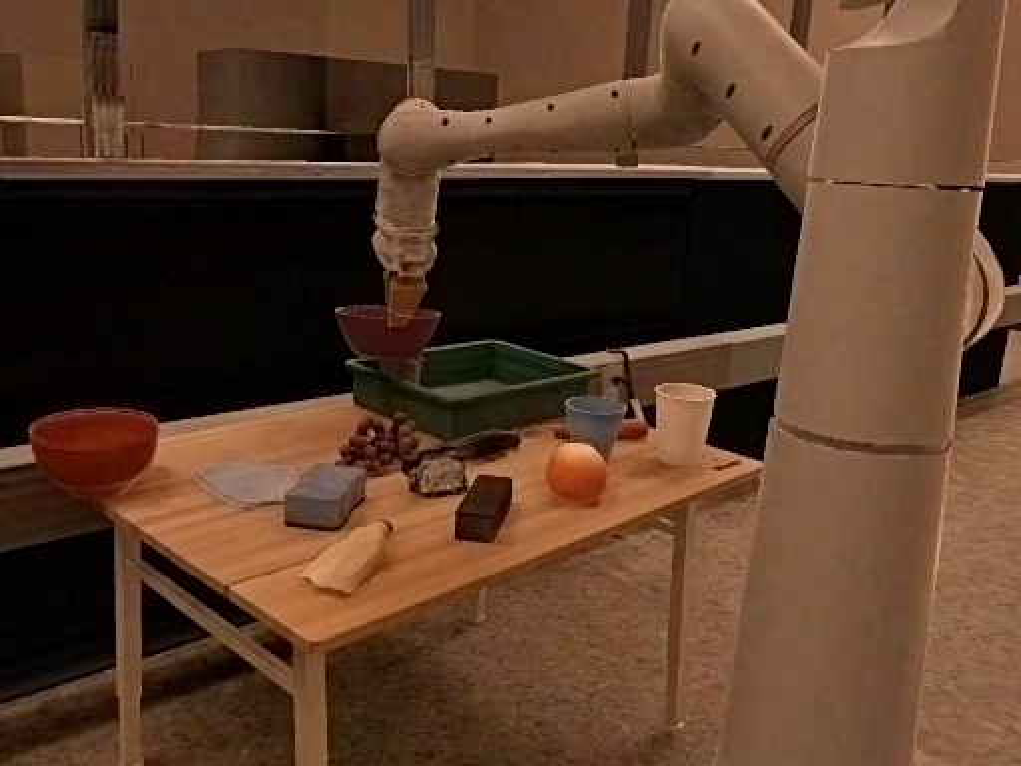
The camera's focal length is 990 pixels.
The direct distance between the red bowl at x=104, y=467 and the purple bowl at x=401, y=344 works out to 0.5 m.
When the blue sponge and the grapes are compared by distance to the camera, the closer is the blue sponge.
Comparing the white cup at x=680, y=415 and the red bowl at x=104, y=467, the more distant object is the white cup.
In this image, the depth of the orange fruit is roughly 1.2 m.
